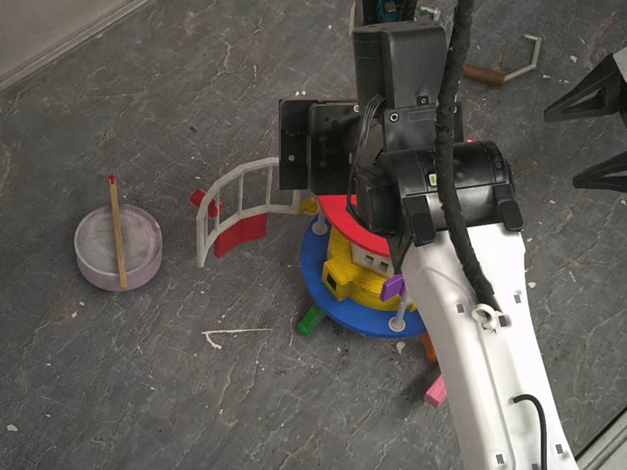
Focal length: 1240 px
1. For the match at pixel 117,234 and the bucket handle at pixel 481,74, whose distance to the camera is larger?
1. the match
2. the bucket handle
2
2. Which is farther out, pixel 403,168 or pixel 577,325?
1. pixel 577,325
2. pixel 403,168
1
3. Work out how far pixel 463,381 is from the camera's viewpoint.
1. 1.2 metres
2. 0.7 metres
2
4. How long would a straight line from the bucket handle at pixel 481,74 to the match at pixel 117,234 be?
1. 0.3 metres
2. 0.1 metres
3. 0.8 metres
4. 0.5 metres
4
